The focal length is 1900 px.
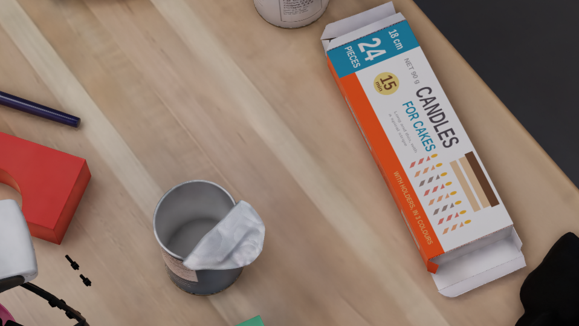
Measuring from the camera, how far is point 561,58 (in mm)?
2931

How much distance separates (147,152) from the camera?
1.780 meters

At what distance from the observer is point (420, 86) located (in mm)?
1763

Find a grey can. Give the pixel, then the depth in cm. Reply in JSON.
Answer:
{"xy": [219, 251], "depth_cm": 162.9}

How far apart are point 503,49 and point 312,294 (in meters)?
1.304

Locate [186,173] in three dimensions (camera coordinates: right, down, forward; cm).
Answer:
(-9.6, 1.0, 176.8)

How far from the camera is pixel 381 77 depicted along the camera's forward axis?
5.802 ft

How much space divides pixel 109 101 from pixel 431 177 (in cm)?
31.9

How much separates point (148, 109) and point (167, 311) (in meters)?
0.205

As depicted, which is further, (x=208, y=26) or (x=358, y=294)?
(x=208, y=26)

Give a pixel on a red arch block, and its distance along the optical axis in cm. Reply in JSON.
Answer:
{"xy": [55, 170], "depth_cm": 173.7}

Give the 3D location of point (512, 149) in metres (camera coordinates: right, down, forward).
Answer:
(0.206, -0.013, 1.760)

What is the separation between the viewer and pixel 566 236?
171.1 cm

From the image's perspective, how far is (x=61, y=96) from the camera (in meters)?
1.810

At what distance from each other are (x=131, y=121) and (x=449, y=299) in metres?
0.347

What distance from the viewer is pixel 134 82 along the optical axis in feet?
5.945

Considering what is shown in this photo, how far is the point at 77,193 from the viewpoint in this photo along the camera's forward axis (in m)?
1.746
